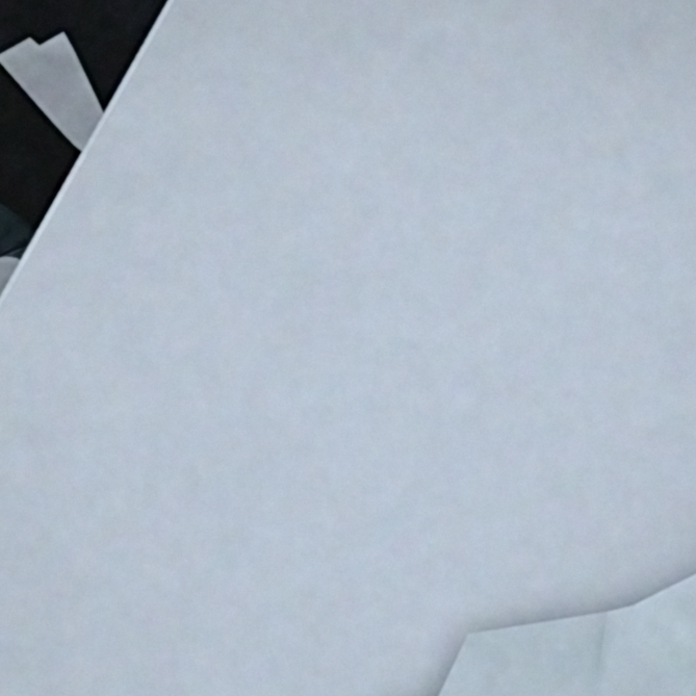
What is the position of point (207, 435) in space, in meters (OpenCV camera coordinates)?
(-0.014, 0.009, 0.338)

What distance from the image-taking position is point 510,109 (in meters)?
0.365

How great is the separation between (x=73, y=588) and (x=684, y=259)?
0.233 ft

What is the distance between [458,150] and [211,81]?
0.101ft

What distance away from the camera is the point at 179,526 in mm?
330

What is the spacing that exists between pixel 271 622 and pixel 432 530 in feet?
0.060

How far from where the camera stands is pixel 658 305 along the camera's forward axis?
0.342m

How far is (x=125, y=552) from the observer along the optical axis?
1.077 ft

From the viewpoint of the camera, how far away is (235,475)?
333 millimetres

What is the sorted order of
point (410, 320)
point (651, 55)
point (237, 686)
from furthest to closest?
1. point (651, 55)
2. point (410, 320)
3. point (237, 686)

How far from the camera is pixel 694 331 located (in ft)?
1.112

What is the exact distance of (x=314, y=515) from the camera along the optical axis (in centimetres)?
32.8

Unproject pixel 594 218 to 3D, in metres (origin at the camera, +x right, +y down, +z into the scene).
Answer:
(0.025, -0.013, 0.352)

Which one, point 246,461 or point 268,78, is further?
point 268,78

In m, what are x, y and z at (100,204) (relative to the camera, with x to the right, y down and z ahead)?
(-0.026, -0.015, 0.364)

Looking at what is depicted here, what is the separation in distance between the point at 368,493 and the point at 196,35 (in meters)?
0.073

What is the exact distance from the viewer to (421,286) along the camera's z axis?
348 mm

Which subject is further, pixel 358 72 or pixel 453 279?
pixel 358 72

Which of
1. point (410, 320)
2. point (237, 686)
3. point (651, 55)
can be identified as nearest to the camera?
point (237, 686)

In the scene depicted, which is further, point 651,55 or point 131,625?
point 651,55

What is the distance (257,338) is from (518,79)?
45mm

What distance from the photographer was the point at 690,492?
324 mm
